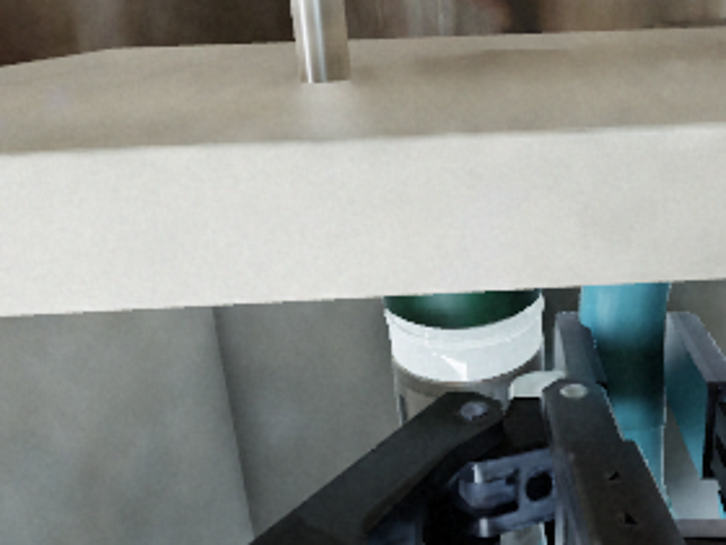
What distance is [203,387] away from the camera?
0.202m

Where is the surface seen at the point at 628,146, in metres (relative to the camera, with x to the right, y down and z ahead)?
(0.027, -0.013, 0.063)

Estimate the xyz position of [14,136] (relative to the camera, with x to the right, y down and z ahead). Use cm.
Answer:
(-3.7, -1.6, 8.5)

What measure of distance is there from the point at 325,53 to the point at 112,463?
0.100 metres

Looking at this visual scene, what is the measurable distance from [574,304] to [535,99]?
0.378 ft

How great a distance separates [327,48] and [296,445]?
0.465 ft

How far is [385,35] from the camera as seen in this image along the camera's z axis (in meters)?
0.836

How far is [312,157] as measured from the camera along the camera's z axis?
7.0 cm

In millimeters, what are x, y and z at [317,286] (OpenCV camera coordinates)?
(-4, 1, 76)

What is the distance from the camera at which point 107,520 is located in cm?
16.1

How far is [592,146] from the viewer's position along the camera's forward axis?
0.064m

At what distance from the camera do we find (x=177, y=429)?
0.189m

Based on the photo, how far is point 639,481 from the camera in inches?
3.46

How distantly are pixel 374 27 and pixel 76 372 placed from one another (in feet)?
2.508

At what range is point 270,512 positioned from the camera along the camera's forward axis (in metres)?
0.232

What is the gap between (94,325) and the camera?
0.155 m
